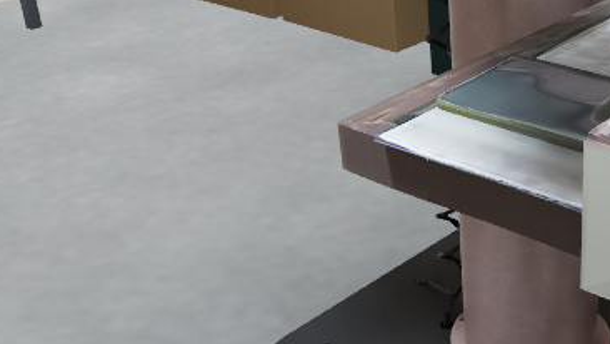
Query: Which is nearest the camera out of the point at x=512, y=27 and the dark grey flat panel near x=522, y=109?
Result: The dark grey flat panel near x=522, y=109
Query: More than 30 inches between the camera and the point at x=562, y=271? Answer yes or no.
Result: Yes
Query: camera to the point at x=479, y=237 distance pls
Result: About 42.9 inches
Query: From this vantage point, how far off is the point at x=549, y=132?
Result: About 20.5 inches
